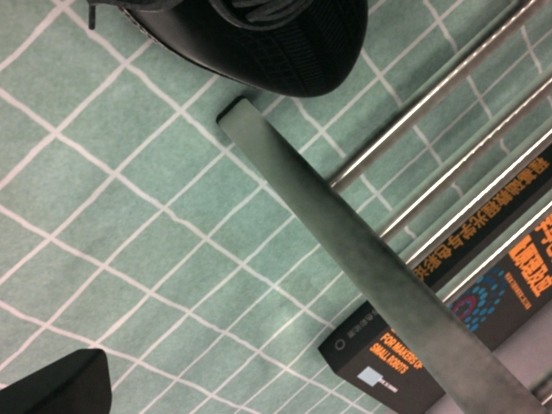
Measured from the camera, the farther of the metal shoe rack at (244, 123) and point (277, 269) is point (277, 269).
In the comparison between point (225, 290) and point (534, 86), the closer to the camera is point (534, 86).
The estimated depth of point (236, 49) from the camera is 28.7 cm.
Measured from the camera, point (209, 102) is 35.3 cm away.
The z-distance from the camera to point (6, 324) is 37.5 cm.
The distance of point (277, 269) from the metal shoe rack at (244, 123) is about 14.3 cm.
